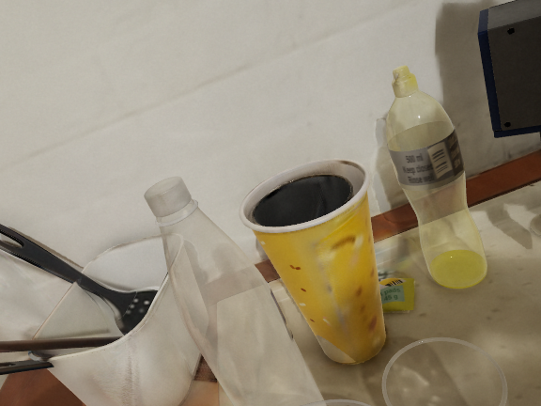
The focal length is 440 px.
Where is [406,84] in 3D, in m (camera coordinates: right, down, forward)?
(0.121, -0.106, 0.398)

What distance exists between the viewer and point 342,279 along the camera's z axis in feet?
1.22

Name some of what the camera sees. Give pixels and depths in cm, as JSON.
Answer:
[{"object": "yellow patterned tumbler", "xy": [323, 258], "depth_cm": 35.5}, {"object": "black slotted spatula", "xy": [130, 308], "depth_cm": 51.5}, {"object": "clear plastic bottle", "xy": [243, 324], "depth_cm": 30.4}]

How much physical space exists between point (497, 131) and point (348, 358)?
242 mm

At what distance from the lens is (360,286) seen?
1.255ft

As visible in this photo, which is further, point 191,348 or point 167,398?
point 191,348

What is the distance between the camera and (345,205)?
337 millimetres

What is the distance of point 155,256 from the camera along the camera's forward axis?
1.779 feet

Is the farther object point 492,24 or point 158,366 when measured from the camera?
point 158,366

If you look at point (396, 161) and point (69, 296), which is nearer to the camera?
point (396, 161)

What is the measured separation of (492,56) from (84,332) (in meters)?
0.47

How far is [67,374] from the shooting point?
0.40 metres

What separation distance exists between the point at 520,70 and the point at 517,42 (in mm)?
19

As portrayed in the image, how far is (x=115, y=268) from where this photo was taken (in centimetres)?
54.7

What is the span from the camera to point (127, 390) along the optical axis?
1.337ft

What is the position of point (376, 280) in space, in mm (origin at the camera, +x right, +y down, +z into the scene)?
(95, 70, 403)

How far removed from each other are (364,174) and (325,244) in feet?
0.23

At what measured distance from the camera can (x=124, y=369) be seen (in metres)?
0.39
